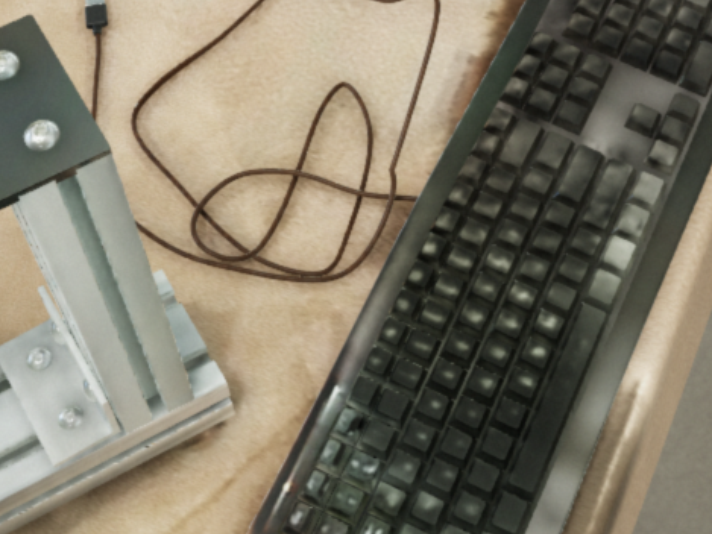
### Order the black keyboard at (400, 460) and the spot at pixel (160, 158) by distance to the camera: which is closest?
the black keyboard at (400, 460)

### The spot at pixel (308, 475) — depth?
738mm

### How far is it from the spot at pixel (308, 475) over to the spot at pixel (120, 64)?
318mm

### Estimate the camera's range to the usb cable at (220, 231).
843mm

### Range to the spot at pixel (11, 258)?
843mm

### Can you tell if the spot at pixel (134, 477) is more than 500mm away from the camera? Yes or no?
yes

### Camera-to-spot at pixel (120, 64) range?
915mm

